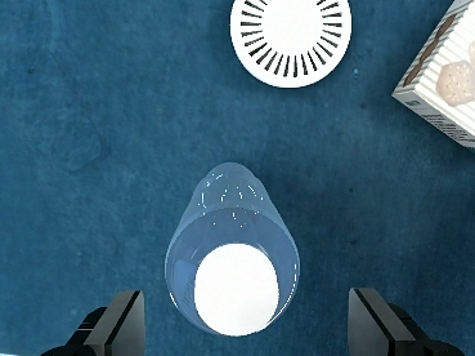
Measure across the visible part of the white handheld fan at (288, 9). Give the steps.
True span ≈ 8.8 cm
Edge pixels: (232, 8), (350, 12)
Apparent span = √((350 - 232)² + (12 - 8)²) = 118 px
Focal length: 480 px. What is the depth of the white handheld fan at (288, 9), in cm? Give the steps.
Depth = focal length · true span / apparent span = 480 · 8.8 / 118 = 35.8 cm
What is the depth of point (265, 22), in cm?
35.5
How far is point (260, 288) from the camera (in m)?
0.173
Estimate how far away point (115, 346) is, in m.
0.113
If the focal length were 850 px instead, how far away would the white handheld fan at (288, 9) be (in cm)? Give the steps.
Depth = focal length · true span / apparent span = 850 · 8.8 / 118 = 63.4 cm
